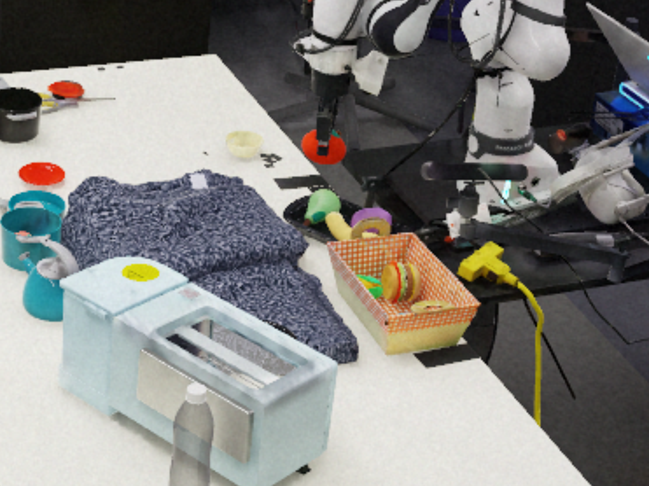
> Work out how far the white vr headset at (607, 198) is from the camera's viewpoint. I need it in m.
About 3.65m.
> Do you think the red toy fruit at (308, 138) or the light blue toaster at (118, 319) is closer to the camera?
The light blue toaster, I think.
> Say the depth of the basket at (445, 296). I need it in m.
It's 3.36m away.
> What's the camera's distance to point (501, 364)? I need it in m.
4.73m, roughly.
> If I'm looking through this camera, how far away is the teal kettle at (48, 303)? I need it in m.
It's 3.24m away.
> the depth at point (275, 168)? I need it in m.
It's about 3.86m away.
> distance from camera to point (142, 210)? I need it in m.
Point (142, 210) sits about 3.44m away.
